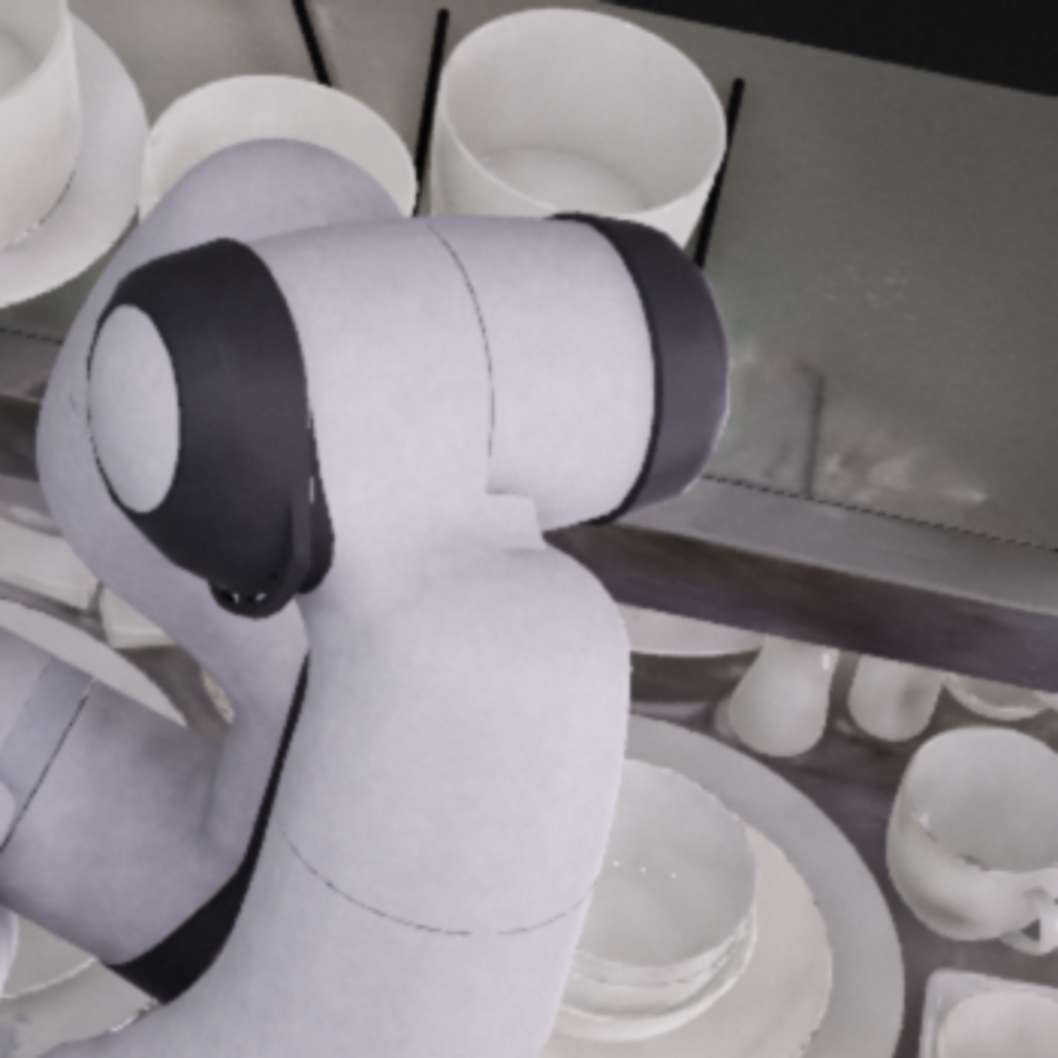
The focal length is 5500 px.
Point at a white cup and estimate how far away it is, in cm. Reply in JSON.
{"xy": [972, 782], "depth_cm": 253.1}
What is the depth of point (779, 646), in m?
2.54
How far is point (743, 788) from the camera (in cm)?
251.3
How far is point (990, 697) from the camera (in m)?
2.61
